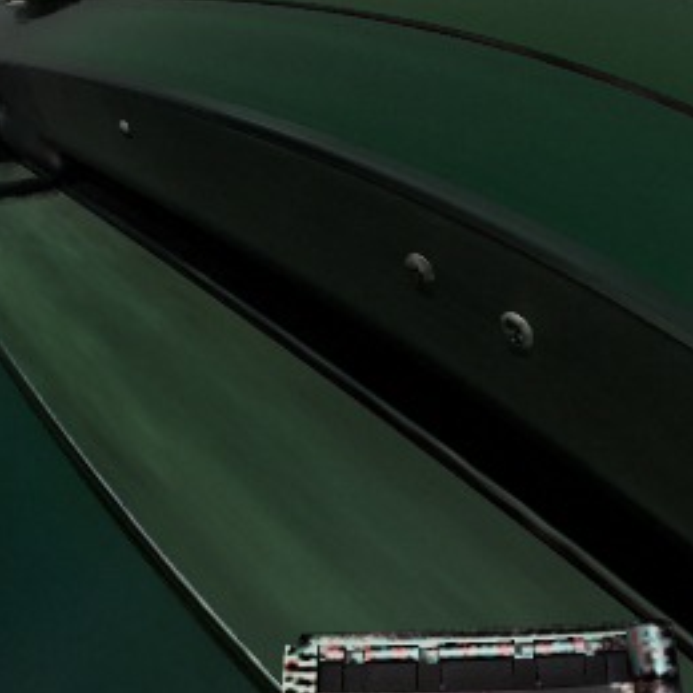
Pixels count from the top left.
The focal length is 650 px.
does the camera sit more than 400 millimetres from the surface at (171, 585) no
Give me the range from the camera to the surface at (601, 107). The surface at (601, 107) lies at roughly 183 millimetres from the camera.
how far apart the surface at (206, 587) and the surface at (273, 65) The distance from the surface at (206, 587) to the surface at (273, 65) is 189 millimetres.
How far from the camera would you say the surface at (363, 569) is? The camera sees the surface at (363, 569) at a depth of 185 millimetres.
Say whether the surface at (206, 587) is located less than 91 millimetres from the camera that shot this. no
